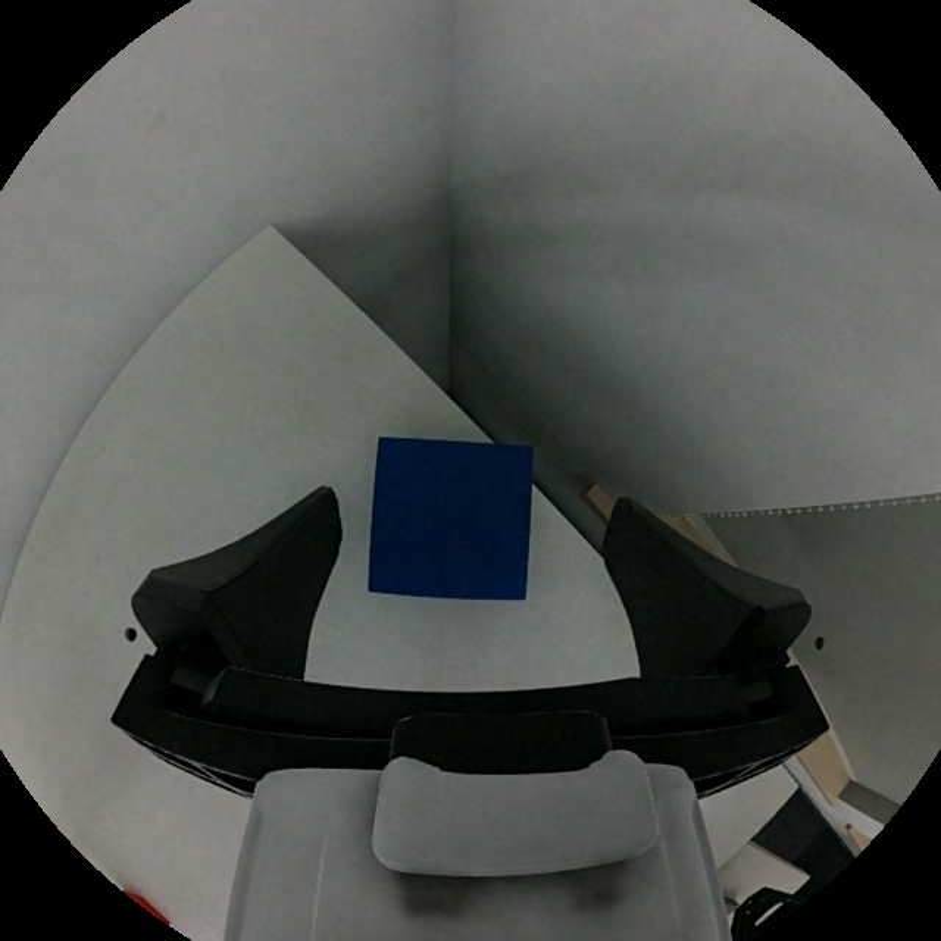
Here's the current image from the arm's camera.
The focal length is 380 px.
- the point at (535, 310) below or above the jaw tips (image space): above
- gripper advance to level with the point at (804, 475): 8 centimeters
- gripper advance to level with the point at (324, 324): 9 centimeters
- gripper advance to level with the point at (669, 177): 10 centimeters
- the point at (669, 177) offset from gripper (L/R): 10 centimeters right
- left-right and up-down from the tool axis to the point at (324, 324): 8 centimeters left, 6 centimeters up
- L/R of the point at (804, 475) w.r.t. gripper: right
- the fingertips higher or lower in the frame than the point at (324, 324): lower
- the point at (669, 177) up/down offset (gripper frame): 14 centimeters up
